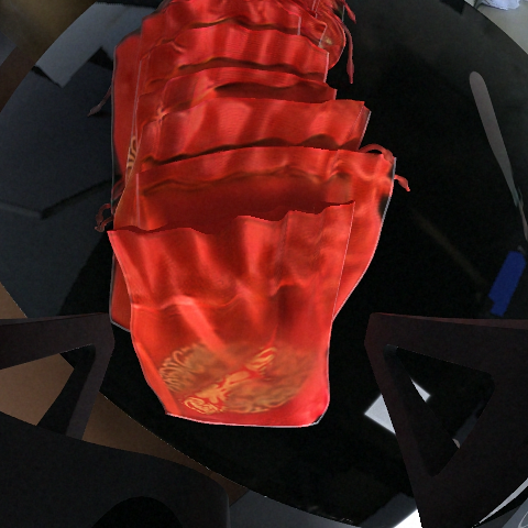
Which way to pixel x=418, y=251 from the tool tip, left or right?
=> Right
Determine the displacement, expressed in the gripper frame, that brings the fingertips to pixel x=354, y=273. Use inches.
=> Right 2.2 inches, up 0.5 inches, forward 1.3 inches
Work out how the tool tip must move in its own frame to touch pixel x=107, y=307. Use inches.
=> Left 3.5 inches, down 0.9 inches, forward 2.5 inches
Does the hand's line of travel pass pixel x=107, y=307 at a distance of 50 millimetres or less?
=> No
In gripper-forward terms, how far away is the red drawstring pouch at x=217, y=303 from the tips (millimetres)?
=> 8 millimetres
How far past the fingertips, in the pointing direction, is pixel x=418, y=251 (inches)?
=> 2.3 inches
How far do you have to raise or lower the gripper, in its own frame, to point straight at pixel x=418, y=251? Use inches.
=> Up 0.7 inches
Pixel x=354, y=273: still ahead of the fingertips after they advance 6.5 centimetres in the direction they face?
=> No
